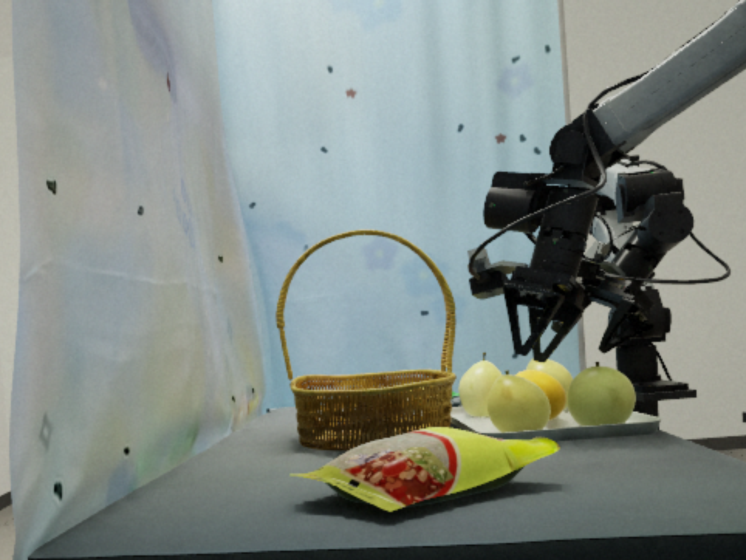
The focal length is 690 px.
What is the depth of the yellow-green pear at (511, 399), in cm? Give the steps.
Actual size ≈ 7.1 cm
Edge pixels: (487, 402), (547, 397)
Apparent size = √((547 - 487)² + (402 - 397)²) = 60 px
Depth = focal length · actual size / apparent size = 690 · 7.1 / 60 = 81.7 cm
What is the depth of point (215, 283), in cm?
115.8
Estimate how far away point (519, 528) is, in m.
0.485
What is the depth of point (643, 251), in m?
1.001
